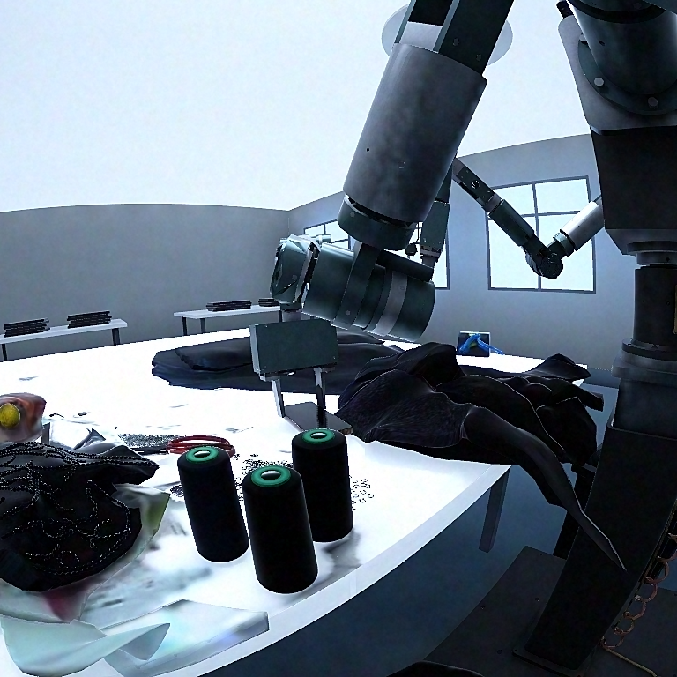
- From the camera's viewpoint, is the spot at pixel [213, 605] closer in than the dark garment near [167, 364]? Reply YES or NO.
- YES
- How far is the black thread cone near [283, 539] located from the dark garment near [167, 364]? Spell it out.
- one thousand nine millimetres
- Okay, how far behind the black thread cone near [283, 539] does the black garment near [460, 409] sit? Spell it out.
- two hundred twenty-seven millimetres
